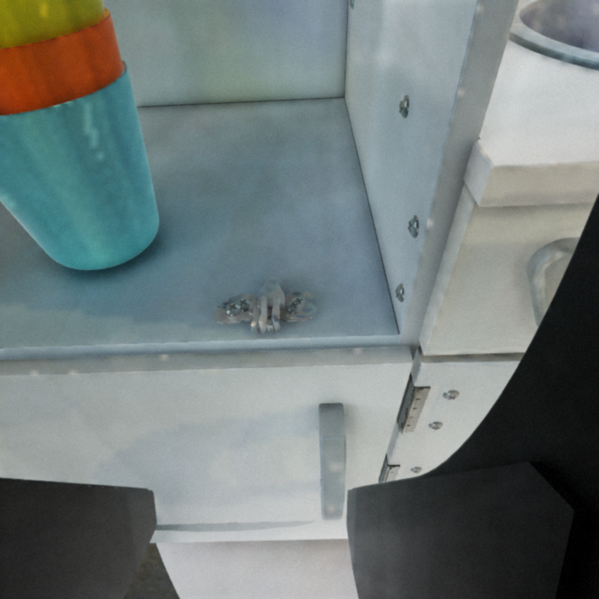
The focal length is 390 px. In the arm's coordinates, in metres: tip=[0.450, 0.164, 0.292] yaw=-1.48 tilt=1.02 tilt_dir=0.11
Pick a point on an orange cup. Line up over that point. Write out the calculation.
Orange cup: at (37, 69)
Spot straight below the gripper: below the picture
Gap right in the picture ≈ -0.071 m
Gap up in the picture ≈ 0.114 m
Picture right, in the arm's axes = (cos(yaw), sin(yaw)) = (cos(-1.48), sin(-1.48)) = (0.091, -0.996)
Picture up, in the arm's axes = (-sin(yaw), cos(yaw)) = (0.996, 0.091)
Move = gap right × picture right + gap up × picture up = -0.071 × (0.091, -0.996) + 0.114 × (0.996, 0.091) = (0.107, 0.081) m
New position = tip + move = (0.450, 0.164) + (0.107, 0.081) = (0.557, 0.245) m
Distance to move = √(0.107² + 0.081²) = 0.134 m
Lined up to begin with (within 0.02 m)? 0.134 ≥ 0.02, so no
